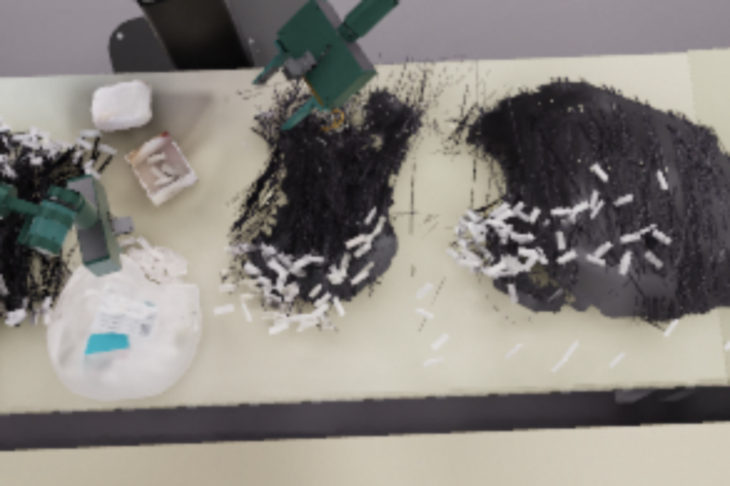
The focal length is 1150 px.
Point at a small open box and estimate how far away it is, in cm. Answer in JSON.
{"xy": [158, 143], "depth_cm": 208.9}
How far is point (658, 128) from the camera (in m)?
2.06
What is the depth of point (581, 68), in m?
2.15
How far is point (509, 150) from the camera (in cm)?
204.8
